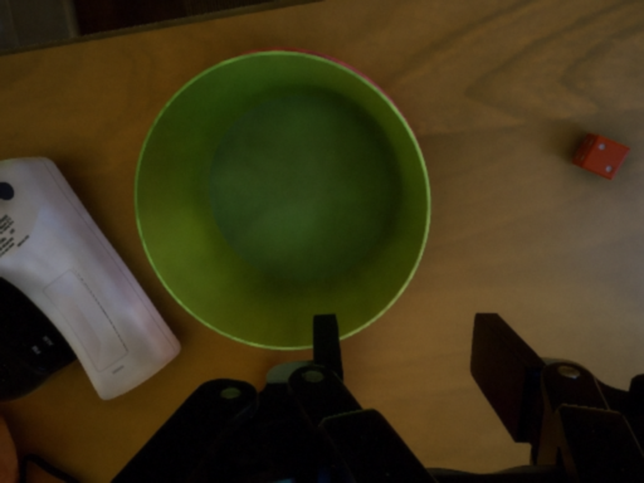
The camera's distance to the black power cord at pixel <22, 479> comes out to 34.5 centimetres.
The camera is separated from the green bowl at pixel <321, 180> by 24.9 centimetres.
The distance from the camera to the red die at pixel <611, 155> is 22.5 centimetres.
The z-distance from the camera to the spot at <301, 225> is 25.5 centimetres.
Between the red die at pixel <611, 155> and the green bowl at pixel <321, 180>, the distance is 12.6 centimetres.
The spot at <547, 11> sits 22.9 centimetres from the camera.
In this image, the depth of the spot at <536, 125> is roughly 24.1 centimetres.
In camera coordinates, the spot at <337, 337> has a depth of 14.7 centimetres.
